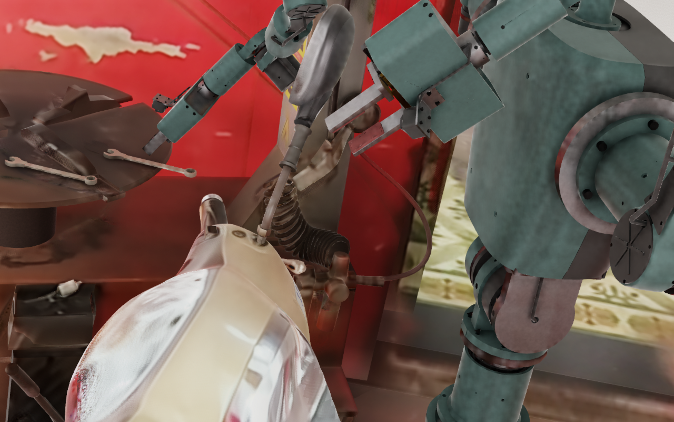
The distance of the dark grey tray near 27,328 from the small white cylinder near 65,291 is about 9cm.
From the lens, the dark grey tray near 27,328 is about 189cm away.
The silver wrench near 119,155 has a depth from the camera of 195cm.
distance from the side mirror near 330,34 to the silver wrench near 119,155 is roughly 86cm
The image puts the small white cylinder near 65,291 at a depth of 194cm.
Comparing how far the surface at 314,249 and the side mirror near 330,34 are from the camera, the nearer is the side mirror near 330,34.
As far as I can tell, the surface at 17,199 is 177cm from the camera.
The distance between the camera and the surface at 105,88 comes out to 221cm.
